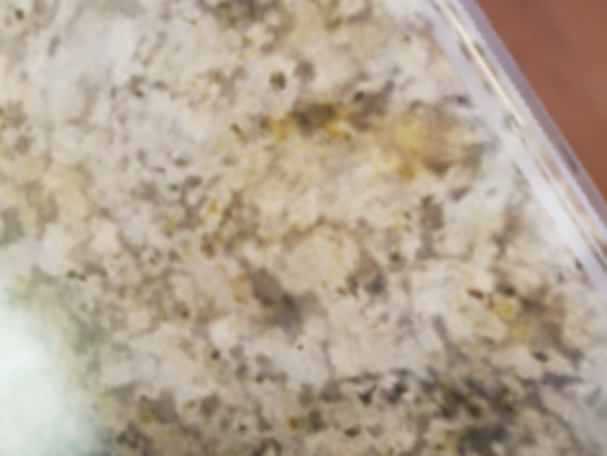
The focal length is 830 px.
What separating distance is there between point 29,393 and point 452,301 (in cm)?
12.4

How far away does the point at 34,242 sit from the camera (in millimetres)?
228

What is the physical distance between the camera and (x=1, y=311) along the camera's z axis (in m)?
0.234

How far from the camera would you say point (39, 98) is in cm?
22.2

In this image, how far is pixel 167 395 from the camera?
8.73 inches

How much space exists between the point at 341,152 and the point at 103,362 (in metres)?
0.088

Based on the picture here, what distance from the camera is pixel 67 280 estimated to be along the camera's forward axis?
0.226m

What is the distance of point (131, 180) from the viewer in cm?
21.7

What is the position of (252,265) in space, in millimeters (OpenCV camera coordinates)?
(-13, 10, 210)

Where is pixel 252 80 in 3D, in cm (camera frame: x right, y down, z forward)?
(-1.3, -3.5, 20.5)

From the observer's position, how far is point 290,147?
0.204m

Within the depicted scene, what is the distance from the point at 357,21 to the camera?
196 millimetres

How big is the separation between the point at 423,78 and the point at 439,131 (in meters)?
0.013

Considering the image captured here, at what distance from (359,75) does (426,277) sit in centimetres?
5.0

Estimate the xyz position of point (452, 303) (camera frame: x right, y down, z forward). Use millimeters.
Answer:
(35, 18, 197)

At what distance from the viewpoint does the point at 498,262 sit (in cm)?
19.3

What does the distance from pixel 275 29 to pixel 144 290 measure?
0.075 m
